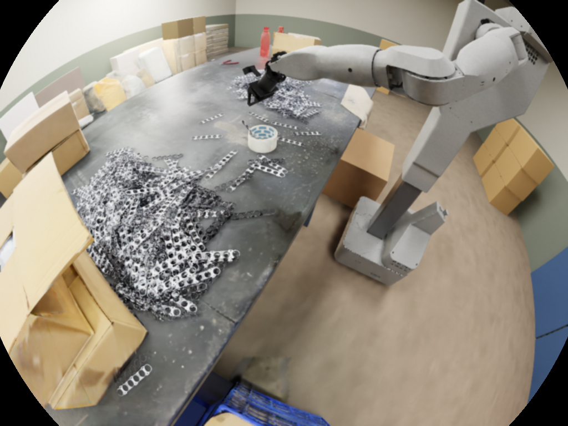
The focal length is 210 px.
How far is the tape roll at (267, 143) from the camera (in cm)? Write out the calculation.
True size ≈ 9.2 cm
Edge pixels: (248, 138), (277, 138)
Size in pixels = 277 − 248 = 29 px
Depth = focal length × true size / size in pixels = 210 × 9.2 / 29 = 66.6 cm
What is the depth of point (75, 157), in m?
0.557
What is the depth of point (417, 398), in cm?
85.5
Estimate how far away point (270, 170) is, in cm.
61.2
